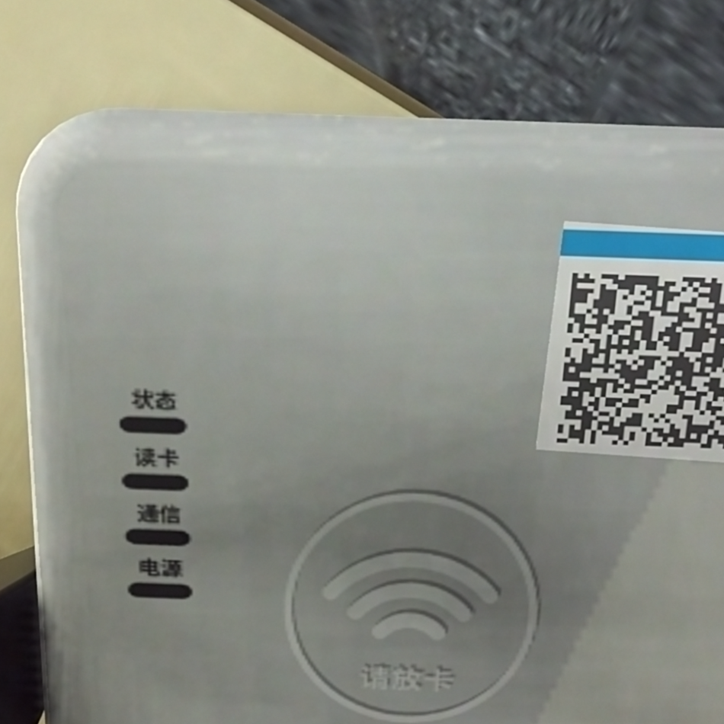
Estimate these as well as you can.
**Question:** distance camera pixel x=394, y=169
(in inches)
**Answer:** 3.0 in

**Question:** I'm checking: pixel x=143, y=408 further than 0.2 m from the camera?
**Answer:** no

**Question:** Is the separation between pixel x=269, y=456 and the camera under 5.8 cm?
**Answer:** no

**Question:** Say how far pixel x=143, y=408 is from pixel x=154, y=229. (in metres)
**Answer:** 0.018 m

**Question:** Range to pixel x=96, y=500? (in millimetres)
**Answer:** 83 mm

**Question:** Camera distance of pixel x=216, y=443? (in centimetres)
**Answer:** 8.1 cm

